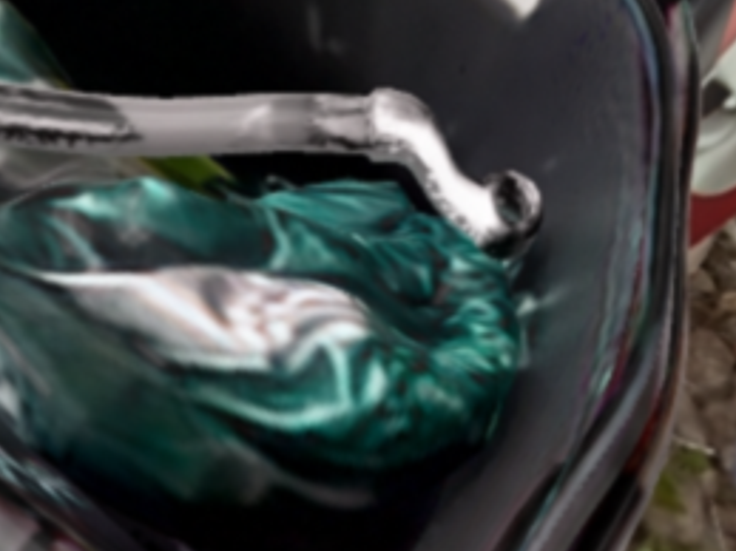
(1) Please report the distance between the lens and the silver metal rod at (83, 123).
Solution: 5.3 in
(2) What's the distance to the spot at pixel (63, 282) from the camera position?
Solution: 4.6 in
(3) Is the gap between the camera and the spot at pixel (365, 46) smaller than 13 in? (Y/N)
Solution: Y
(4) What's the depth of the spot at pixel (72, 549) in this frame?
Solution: 3.4 in
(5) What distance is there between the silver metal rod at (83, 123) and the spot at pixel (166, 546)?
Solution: 3.7 in
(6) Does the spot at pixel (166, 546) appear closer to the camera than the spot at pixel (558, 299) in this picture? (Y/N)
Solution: Y
